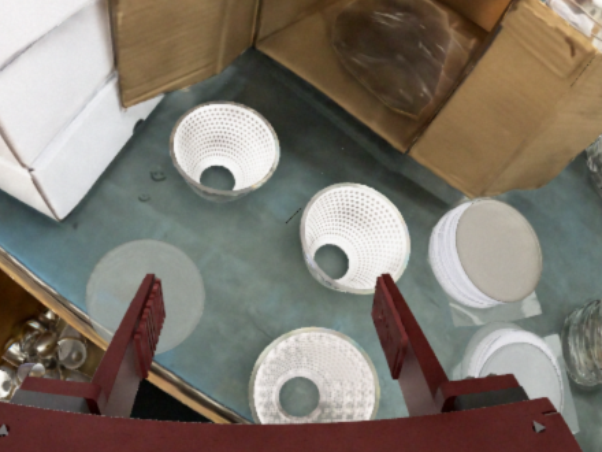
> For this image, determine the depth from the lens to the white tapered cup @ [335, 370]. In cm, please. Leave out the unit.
27.4
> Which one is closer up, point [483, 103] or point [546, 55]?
point [546, 55]
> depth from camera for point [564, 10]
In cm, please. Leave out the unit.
29.5
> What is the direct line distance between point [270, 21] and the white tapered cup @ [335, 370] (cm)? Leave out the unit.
30.8
